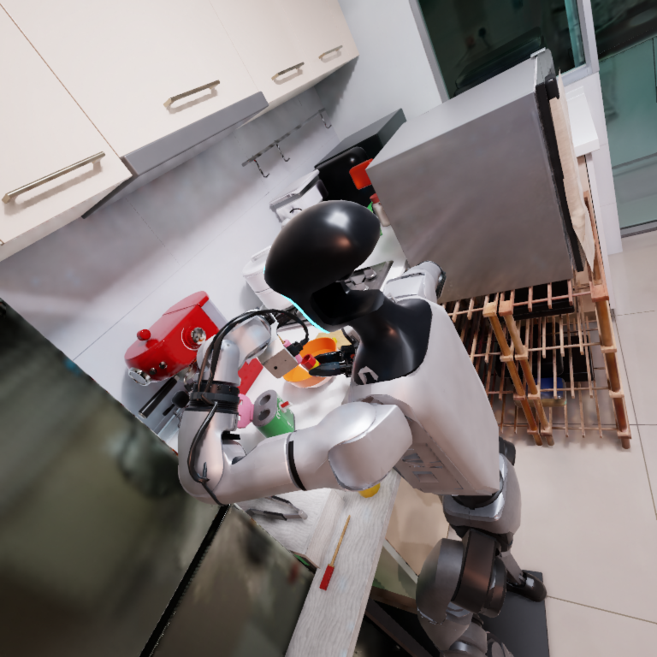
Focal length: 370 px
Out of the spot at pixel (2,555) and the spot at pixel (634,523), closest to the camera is the spot at pixel (2,555).
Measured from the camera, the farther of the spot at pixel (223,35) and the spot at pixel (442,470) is the spot at pixel (223,35).
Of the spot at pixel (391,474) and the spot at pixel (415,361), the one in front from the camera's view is the spot at pixel (415,361).
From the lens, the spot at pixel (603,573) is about 40.7 in away.
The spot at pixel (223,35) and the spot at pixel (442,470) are 51.1 in apart.
